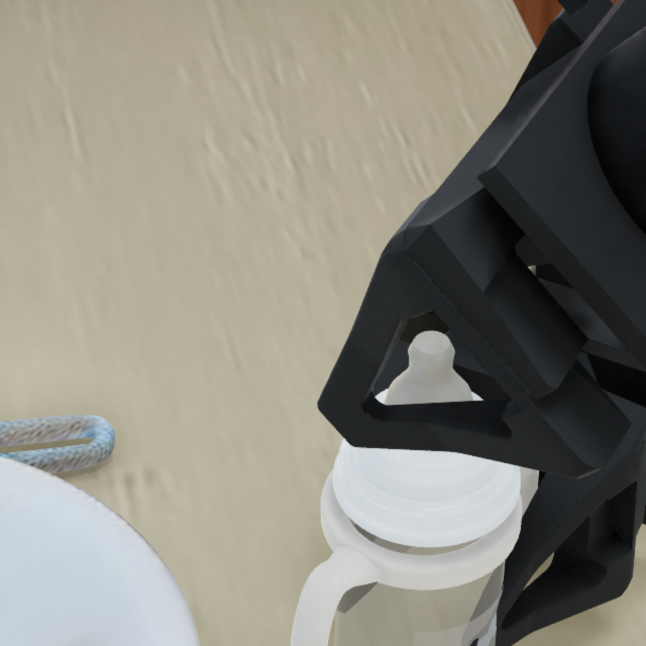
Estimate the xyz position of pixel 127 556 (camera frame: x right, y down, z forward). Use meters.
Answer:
(-0.056, 0.067, 0.684)

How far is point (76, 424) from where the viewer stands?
0.796 m

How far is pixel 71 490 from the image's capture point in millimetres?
704

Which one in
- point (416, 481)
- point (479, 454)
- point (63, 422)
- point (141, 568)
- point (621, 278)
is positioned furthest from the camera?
point (63, 422)

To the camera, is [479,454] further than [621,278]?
Yes

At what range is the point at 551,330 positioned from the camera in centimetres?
51.0

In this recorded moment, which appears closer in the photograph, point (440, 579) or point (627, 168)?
point (627, 168)

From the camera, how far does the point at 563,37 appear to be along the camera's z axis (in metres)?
0.570

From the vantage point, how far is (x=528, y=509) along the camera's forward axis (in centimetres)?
68.2

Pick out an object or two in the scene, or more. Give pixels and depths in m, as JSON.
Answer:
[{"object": "bottle brush", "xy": [21, 434], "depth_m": 0.796}, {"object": "white collar", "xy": [493, 502], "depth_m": 0.638}]

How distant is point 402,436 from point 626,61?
10.6 cm

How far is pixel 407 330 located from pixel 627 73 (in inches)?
9.86

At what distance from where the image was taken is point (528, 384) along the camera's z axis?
50.5 cm

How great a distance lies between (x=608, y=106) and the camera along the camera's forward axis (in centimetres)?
50.6

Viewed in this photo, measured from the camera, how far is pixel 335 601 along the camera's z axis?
63.3 cm

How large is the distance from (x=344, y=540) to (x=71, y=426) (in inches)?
6.95

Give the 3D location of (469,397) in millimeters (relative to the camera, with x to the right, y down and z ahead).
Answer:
(39, 20, 635)

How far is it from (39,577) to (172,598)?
2.18 inches
